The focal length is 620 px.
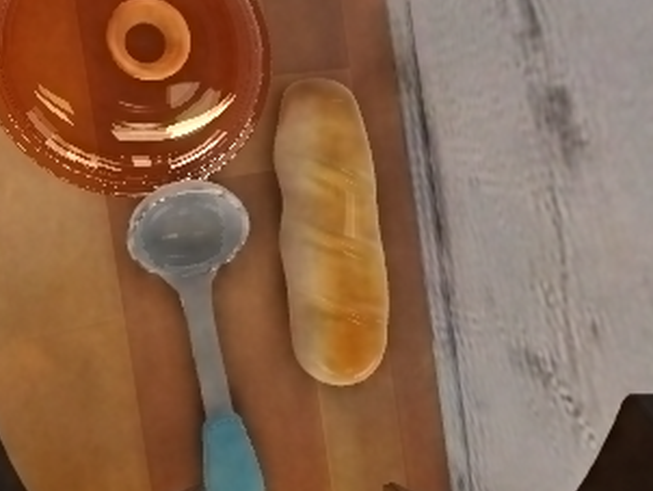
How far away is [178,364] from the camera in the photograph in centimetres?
19.9

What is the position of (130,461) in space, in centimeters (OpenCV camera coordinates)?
(-6.1, 6.5, 19.6)

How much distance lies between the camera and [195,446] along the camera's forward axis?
204mm

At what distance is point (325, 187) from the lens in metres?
0.189

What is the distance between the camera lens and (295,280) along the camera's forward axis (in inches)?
7.90

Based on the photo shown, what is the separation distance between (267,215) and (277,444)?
7.7 cm

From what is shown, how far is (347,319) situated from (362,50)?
0.094 metres

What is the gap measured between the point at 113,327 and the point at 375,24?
136 mm

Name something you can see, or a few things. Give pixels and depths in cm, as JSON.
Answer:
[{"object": "transparent amber lid", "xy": [156, 94], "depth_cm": 17.1}, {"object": "grey spoon", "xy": [182, 247], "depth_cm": 19.2}]

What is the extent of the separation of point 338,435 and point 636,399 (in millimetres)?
186

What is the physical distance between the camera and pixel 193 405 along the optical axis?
203mm

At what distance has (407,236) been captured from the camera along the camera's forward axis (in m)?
0.232

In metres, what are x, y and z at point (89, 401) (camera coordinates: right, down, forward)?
(-0.072, 0.046, 0.188)

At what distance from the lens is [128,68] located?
0.518ft

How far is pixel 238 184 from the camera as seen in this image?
20.1 centimetres
